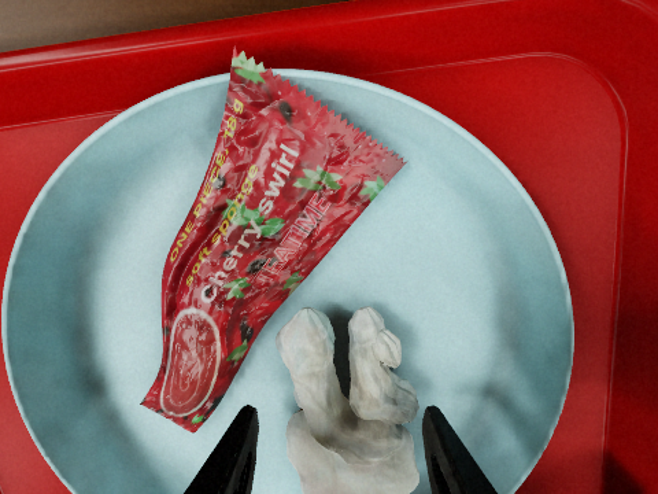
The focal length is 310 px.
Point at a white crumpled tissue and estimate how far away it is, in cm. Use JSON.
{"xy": [344, 449], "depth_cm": 10.7}
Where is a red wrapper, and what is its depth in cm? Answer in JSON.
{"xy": [233, 269], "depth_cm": 10.1}
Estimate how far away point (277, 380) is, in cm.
12.4
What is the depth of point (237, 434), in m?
0.09
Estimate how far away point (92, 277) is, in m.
0.11
